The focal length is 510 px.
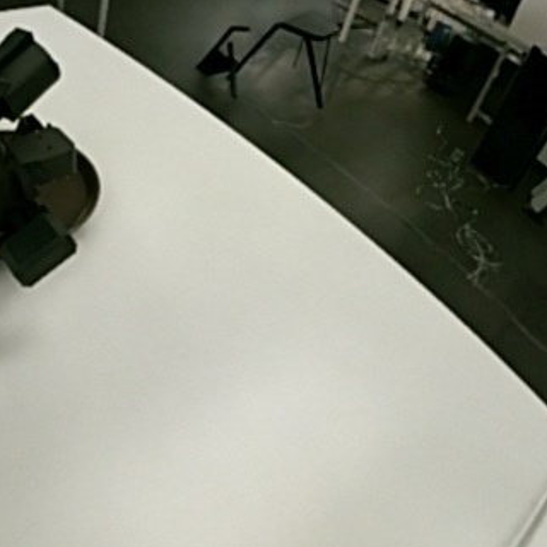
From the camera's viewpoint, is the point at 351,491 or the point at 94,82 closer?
the point at 351,491

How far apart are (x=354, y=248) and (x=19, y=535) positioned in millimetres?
561

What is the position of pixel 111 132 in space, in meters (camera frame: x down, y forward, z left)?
(-0.227, 0.756, 0.251)

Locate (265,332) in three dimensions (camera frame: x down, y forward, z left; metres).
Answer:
(0.065, 0.560, 0.008)

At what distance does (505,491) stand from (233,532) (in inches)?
12.69

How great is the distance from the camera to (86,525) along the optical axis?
35.2 cm

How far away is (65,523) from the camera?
0.347 m

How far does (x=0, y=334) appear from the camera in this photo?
1.469 ft

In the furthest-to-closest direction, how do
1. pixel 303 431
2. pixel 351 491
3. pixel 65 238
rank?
1. pixel 303 431
2. pixel 351 491
3. pixel 65 238

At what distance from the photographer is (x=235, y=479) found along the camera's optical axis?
0.426 meters

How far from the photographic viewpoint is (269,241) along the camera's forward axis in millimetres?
674

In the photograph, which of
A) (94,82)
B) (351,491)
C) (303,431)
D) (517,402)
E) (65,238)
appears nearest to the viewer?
(65,238)

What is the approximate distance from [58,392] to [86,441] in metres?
0.057

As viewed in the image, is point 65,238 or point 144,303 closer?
point 65,238

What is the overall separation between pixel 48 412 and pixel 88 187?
1.031 ft

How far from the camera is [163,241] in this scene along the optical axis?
2.009 feet

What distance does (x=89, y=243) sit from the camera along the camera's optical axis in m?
0.572

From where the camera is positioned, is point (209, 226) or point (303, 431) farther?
point (209, 226)

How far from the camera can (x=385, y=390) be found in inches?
21.84

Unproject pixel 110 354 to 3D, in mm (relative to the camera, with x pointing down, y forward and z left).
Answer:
(80, 476, 160)

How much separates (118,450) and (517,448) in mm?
465

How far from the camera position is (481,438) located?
548 mm

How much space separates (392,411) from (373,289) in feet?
0.612
